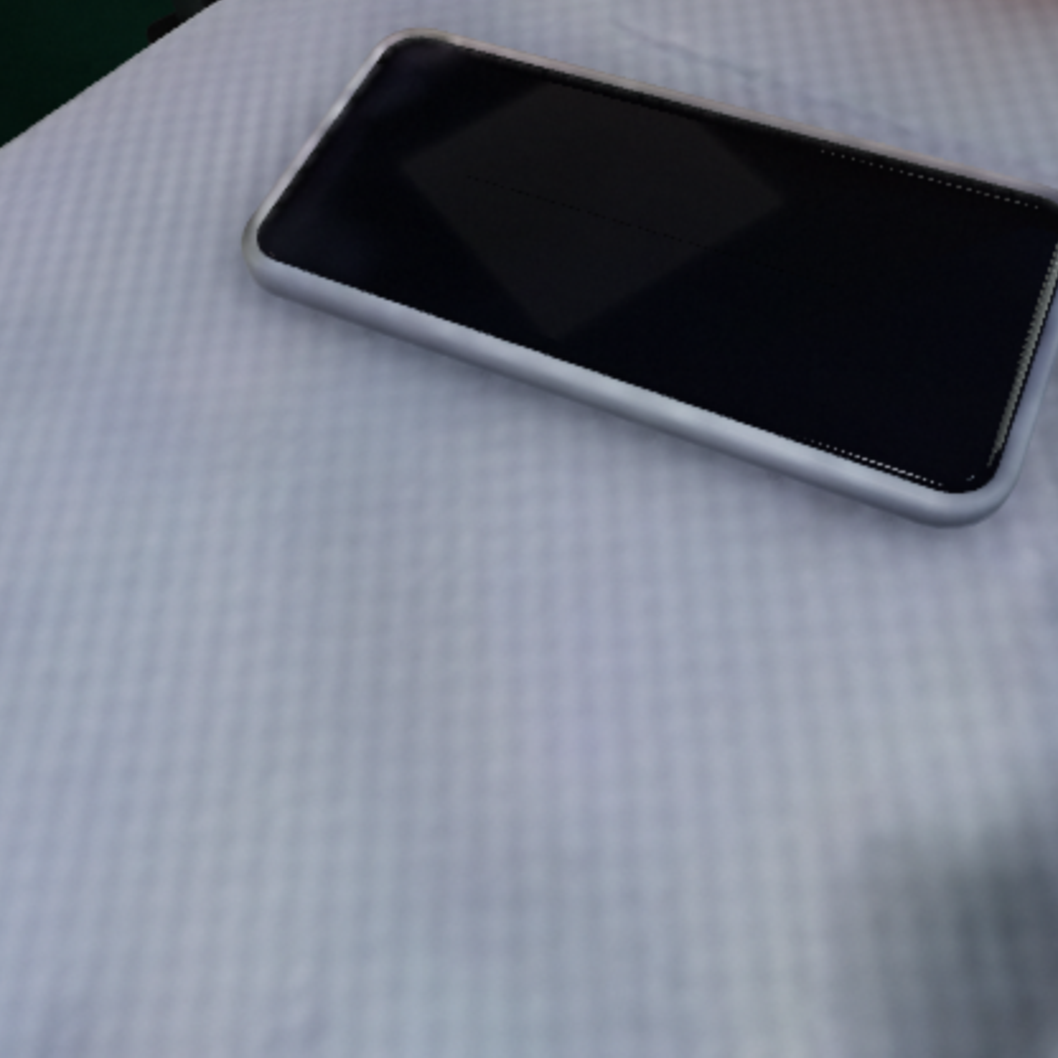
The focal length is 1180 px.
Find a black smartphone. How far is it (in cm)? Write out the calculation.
Pixel: (807, 331)
Edges: (313, 131), (1049, 377)
Size in the image = √((1049 - 313)² + (377 - 131)²) = 776 px
Actual size ≈ 15.8 cm
Depth = focal length × actual size / size in the image = 1180 × 15.8 / 776 = 24.0 cm
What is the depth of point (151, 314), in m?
0.259
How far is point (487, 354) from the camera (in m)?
0.231
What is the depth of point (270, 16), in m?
0.309
